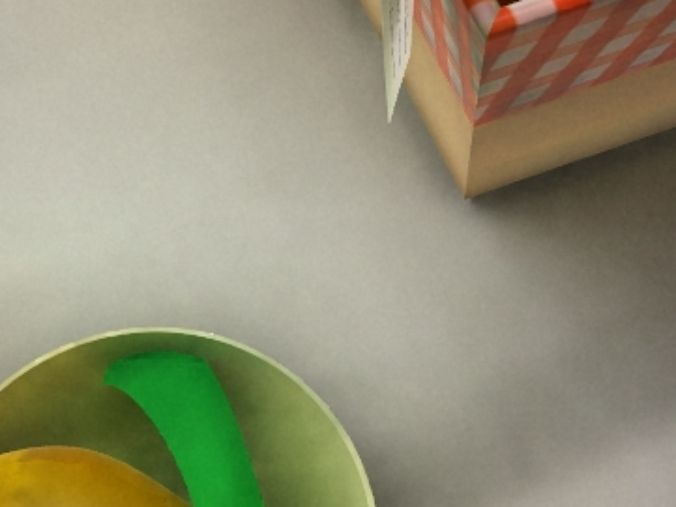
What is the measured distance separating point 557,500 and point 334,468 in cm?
5.4

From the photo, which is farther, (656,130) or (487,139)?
(656,130)

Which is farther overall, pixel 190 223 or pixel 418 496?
pixel 190 223

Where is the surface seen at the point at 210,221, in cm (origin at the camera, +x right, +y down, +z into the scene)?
(-3.0, -0.8, 25.0)

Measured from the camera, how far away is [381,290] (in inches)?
9.53

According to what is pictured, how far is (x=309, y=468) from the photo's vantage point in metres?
0.203

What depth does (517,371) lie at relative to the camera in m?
0.234

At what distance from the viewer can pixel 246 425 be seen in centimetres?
21.0

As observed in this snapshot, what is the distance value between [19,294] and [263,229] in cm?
5.9

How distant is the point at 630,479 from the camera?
0.223 m

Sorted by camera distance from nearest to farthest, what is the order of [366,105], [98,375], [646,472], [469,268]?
[98,375]
[646,472]
[469,268]
[366,105]

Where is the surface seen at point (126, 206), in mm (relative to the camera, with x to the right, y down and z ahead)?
(-51, -11, 251)

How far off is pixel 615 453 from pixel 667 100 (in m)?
0.076

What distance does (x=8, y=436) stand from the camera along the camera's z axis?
19.8cm

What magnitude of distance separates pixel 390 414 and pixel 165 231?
6.9 centimetres

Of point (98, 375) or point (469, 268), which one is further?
point (469, 268)

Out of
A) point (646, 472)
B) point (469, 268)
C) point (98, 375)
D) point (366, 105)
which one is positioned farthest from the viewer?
point (366, 105)

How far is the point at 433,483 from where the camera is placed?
0.222 metres

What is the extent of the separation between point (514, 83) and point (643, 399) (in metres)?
0.088

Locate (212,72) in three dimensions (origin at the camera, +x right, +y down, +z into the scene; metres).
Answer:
(-0.032, -0.047, 0.269)

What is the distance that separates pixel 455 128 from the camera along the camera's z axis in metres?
0.216

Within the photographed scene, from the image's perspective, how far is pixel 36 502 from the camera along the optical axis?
16.1 cm

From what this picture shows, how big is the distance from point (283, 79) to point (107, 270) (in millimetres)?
68
